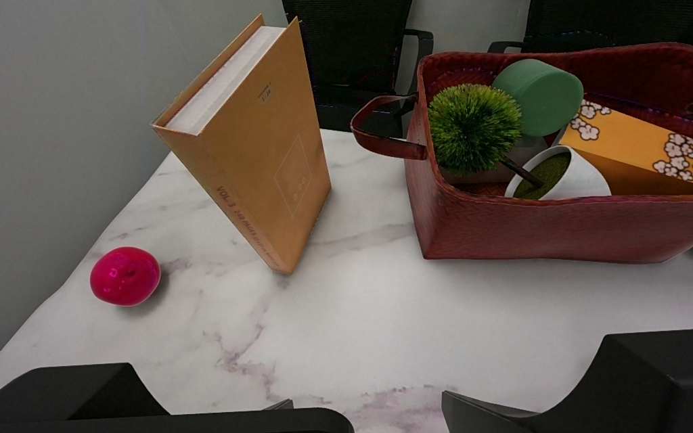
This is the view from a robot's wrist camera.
Operator: the orange brown book seen at column 277, row 205 or point column 325, row 144 nearer to camera
Format: JSON
Robot: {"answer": "orange brown book seen at column 277, row 205"}
Operator: Work out whether point column 389, row 129 or the green spiky potted plant seen at column 460, row 111 is the more distant one. Format: JSON
Robot: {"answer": "point column 389, row 129"}
Operator: Straight-line distance, the green spiky potted plant seen at column 460, row 111 to the orange brown book seen at column 277, row 205? Answer in millimeters. Format: JSON
Robot: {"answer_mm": 234}
Operator: how far past point column 411, row 180 is point column 2, row 343, depth-wise
Answer in millimeters. Format: JSON
Robot: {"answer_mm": 512}
Operator: How far is point column 2, row 343 to the pink ball-like fruit seen at column 140, row 279? Answer in millimeters. Format: JSON
Robot: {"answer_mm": 1144}
Operator: Estimate the camera's range to the pink ball-like fruit seen at column 140, row 279. Answer in millimeters. Format: JSON
Robot: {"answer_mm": 360}
Operator: What's the range from the camera to point column 639, row 264? Answer in millimeters. Format: JSON
Robot: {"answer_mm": 376}
Operator: What depth does the camera see point column 556, row 348 at? Answer in millimeters. Format: JSON
Robot: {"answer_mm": 331}
